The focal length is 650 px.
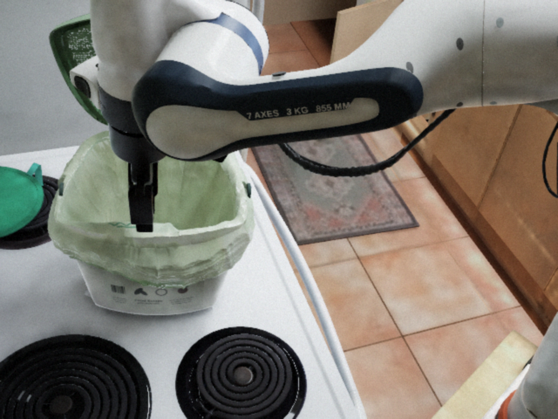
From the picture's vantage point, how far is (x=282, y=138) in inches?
22.75

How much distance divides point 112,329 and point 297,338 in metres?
0.289

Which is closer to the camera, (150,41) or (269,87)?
(269,87)

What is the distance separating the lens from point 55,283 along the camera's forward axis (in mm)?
1062

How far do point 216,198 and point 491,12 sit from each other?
56.1cm

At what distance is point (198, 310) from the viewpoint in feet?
3.404

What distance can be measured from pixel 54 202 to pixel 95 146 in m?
0.109

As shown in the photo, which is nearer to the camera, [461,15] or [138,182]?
[461,15]

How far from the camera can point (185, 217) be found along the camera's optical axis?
1068mm

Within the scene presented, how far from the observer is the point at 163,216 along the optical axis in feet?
3.529

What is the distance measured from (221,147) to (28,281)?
613 mm

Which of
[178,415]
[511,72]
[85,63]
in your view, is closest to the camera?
[511,72]

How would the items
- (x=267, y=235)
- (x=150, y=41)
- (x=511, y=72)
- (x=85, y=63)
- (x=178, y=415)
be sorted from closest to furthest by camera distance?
(x=511, y=72)
(x=150, y=41)
(x=85, y=63)
(x=178, y=415)
(x=267, y=235)

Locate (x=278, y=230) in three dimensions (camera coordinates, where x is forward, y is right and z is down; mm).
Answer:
(1300, -1, 41)

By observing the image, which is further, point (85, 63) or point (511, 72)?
point (85, 63)

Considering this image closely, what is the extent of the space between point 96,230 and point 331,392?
1.351 ft

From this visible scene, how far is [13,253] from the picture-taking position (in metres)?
1.098

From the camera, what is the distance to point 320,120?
0.561m

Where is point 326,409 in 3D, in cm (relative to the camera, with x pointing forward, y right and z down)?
(94.2, 6.9, 28.9)

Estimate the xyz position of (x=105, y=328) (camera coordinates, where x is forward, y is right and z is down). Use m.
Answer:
(1.008, -0.269, 0.184)

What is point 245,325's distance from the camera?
3.399 feet

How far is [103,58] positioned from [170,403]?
0.508 meters

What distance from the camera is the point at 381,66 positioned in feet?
1.760
